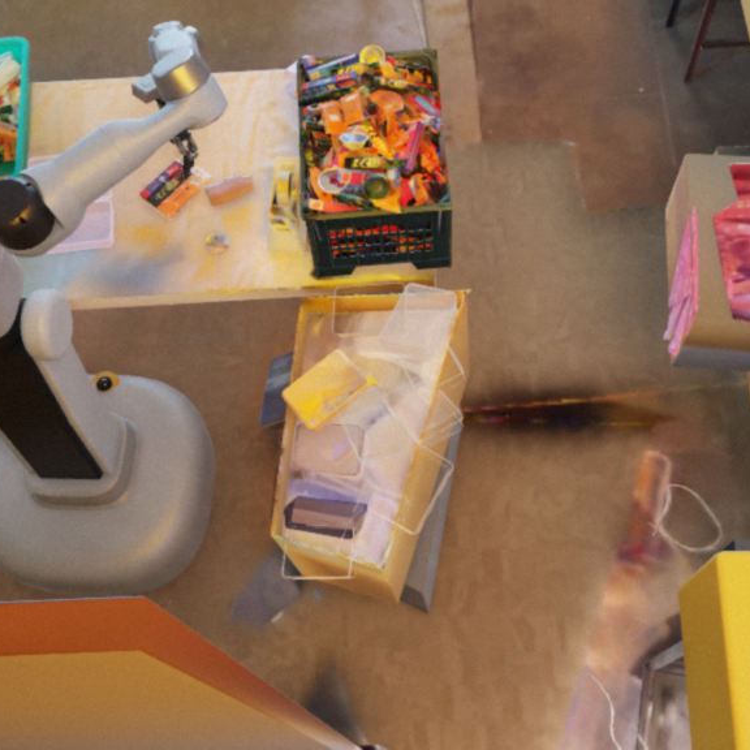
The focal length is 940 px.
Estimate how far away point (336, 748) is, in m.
1.17
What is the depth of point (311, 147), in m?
1.94
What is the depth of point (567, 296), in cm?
276.9
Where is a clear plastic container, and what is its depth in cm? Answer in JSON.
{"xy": [418, 313], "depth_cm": 191.7}
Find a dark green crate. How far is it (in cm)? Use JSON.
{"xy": [436, 216], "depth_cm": 188.6}
